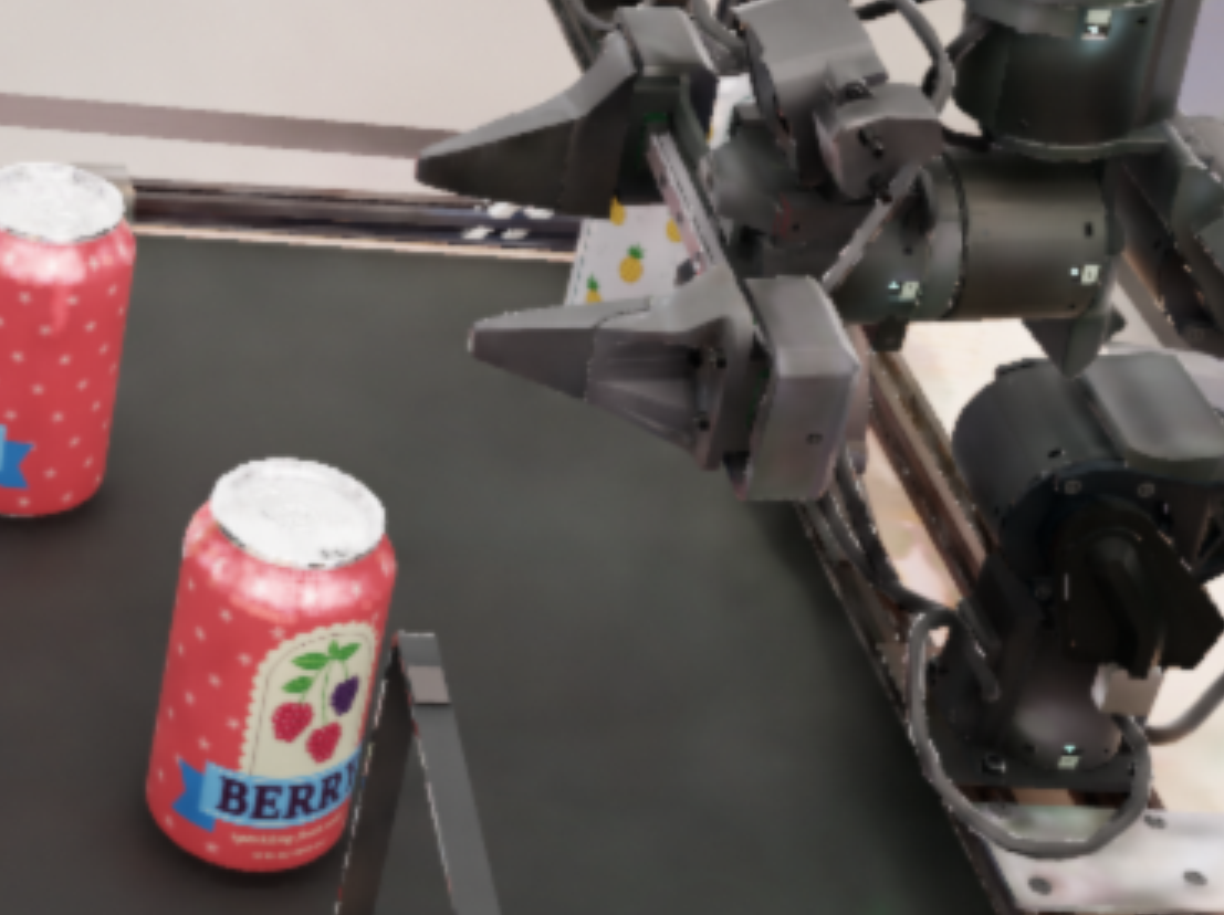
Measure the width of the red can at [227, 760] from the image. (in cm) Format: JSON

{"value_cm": 6.5}

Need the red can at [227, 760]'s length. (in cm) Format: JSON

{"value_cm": 13.0}

